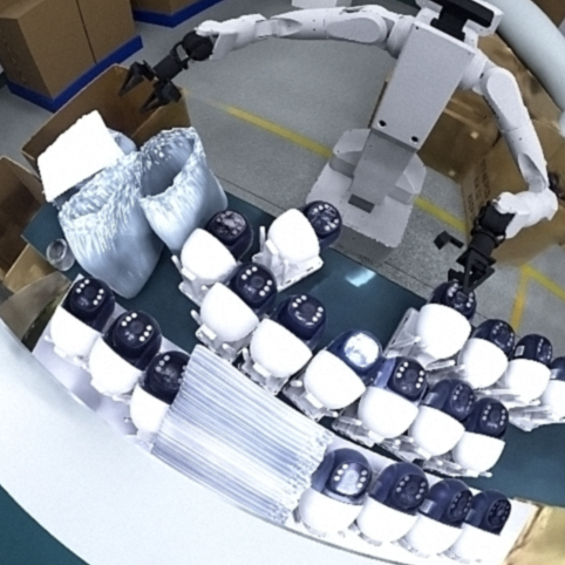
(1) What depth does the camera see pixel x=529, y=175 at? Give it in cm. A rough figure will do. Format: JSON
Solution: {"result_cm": 84}
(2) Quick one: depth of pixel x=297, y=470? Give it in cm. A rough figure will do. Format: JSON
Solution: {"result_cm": 46}
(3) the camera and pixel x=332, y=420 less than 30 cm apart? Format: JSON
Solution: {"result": false}
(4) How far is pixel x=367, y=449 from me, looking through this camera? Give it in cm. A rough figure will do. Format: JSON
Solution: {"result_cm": 68}
